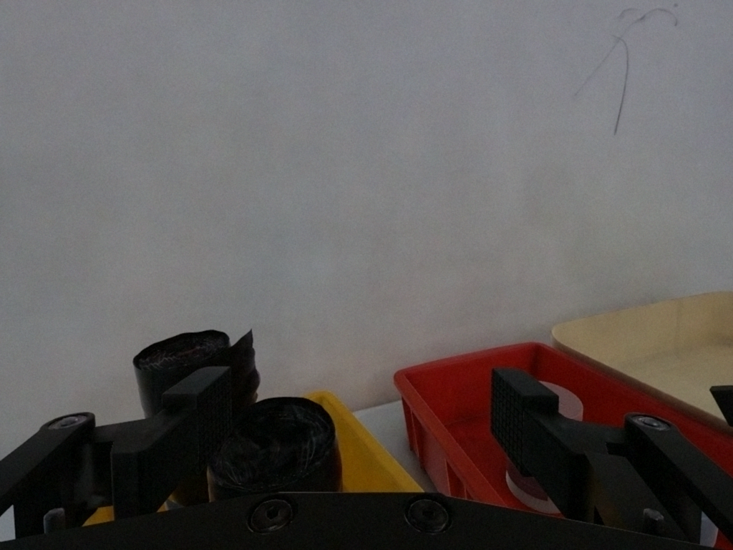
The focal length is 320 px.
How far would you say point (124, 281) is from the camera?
0.28 m

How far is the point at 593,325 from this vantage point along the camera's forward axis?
404 mm

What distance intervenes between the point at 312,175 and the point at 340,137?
0.05 meters

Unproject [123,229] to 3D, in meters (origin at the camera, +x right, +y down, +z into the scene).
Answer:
(-0.210, -0.039, 0.277)

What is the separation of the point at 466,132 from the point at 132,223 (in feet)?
1.12

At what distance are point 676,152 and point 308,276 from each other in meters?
0.55

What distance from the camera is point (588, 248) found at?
44.3cm

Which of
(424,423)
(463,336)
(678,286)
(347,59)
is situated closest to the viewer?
(424,423)

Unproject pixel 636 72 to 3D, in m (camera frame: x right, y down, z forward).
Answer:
(0.344, -0.258, 0.410)

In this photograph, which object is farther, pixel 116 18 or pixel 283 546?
pixel 116 18

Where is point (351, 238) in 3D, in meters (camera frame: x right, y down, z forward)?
(-0.015, -0.039, 0.339)

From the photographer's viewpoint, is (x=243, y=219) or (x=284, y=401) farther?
(x=243, y=219)

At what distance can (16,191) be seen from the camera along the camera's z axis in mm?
251

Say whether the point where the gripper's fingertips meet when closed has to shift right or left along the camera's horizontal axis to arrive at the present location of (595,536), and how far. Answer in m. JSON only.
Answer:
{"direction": "right", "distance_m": 0.023}

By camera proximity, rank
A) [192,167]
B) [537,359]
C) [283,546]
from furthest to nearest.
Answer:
[537,359]
[192,167]
[283,546]

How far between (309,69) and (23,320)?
32.8 cm

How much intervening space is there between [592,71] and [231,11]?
1.334ft

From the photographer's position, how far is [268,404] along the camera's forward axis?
0.414 feet

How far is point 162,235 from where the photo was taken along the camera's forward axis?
28.7cm

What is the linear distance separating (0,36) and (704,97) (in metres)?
0.78

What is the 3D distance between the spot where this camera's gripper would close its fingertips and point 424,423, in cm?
18.7

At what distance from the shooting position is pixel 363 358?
37.0 centimetres

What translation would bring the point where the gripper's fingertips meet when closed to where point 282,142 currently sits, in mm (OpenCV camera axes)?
(-78, -158, 216)

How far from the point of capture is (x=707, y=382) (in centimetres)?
38.0

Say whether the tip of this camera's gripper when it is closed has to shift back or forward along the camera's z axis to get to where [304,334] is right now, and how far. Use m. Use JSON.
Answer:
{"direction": "forward", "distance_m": 0.258}

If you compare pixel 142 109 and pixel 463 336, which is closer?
pixel 142 109

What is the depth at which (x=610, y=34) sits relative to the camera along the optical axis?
15.27 inches
